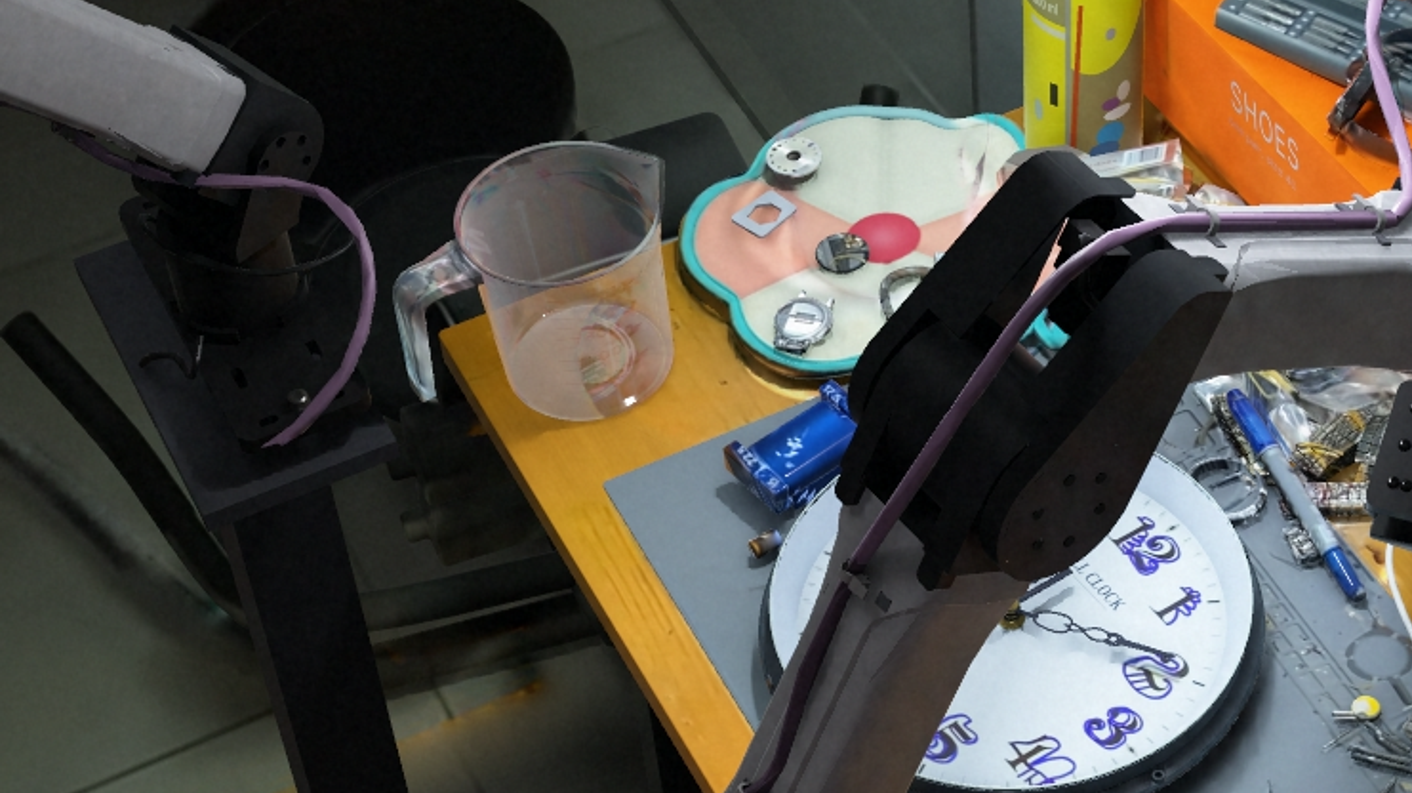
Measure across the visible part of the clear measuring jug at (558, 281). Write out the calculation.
Real span: about 13.6 cm
Endpoints: (392, 290), (664, 276)
Apparent span = sqrt((664 - 392)^2 + (290 - 276)^2) = 272 px
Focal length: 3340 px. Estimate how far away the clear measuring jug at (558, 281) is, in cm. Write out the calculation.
Depth = focal length * real span / apparent span = 3340 * 13.6 / 272 = 167.0 cm
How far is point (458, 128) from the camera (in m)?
2.96
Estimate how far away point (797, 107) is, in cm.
315.1
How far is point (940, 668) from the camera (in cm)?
122.1
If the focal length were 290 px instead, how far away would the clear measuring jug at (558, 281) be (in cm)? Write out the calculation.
Depth = focal length * real span / apparent span = 290 * 13.6 / 272 = 14.5 cm
